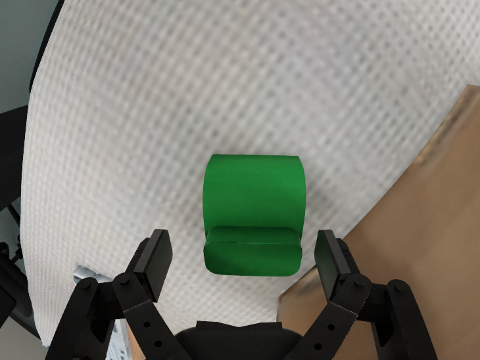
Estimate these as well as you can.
**Question:** I'm about to grab the green block located at (262, 220). How wide is it (centimeters)? Answer in a sentence.
**Answer:** From the image, the width of the green block located at (262, 220) is estimated at 6.2 cm.

**Question:** Give me the depth of the green block located at (262, 220). Answer in centimeters. Answer in a sentence.
**Answer:** The green block located at (262, 220) is at a depth of 15.0 cm.

